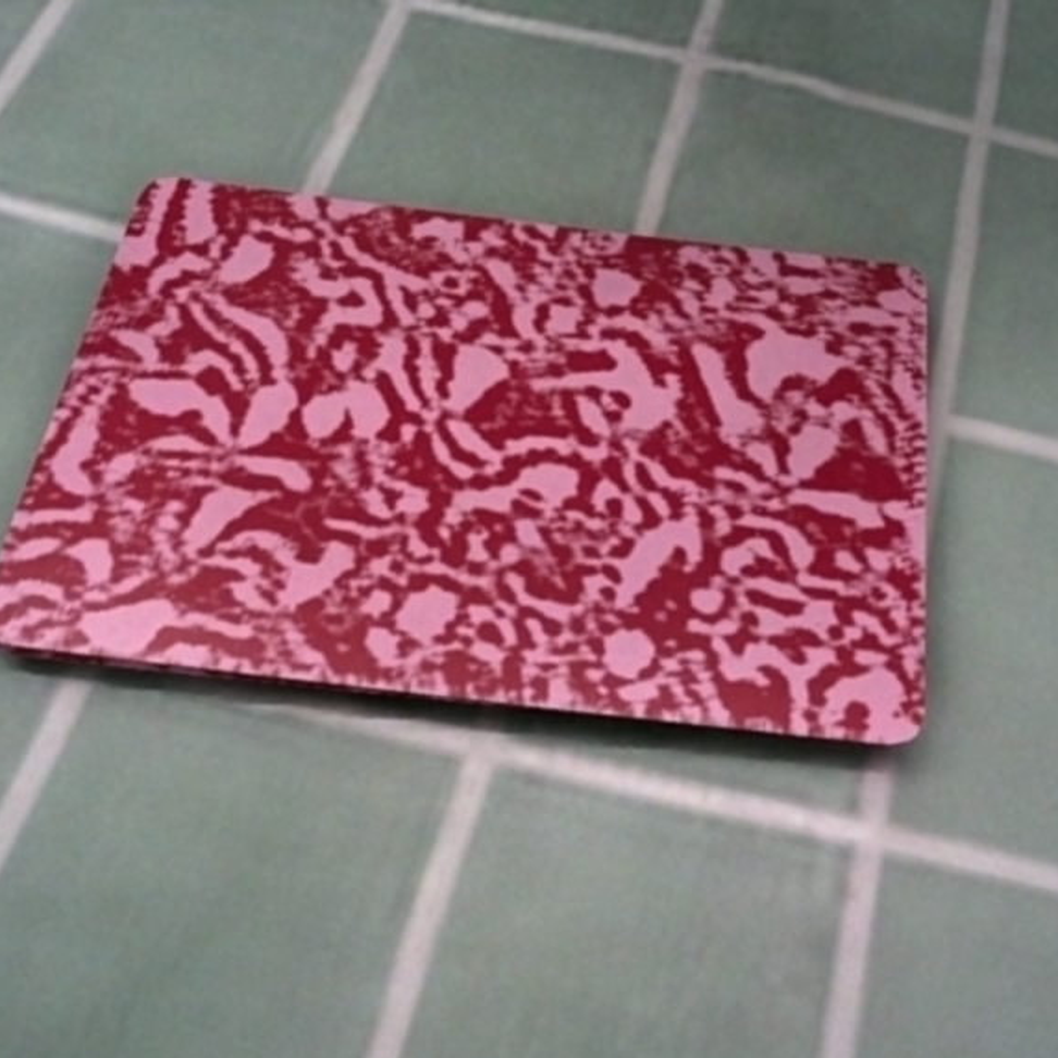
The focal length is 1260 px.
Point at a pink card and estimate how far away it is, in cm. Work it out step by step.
Position in the image: (211, 504)
Opposite edges: (55, 407), (926, 510)
Apparent size = √((926 − 55)² + (510 − 407)²) = 877 px
Physical size ≈ 8.7 cm
Distance = focal length × physical size / apparent size = 1260 × 8.7 / 877 = 12.5 cm
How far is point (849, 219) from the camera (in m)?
0.15
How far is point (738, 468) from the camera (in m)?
0.13
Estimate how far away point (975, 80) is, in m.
0.16
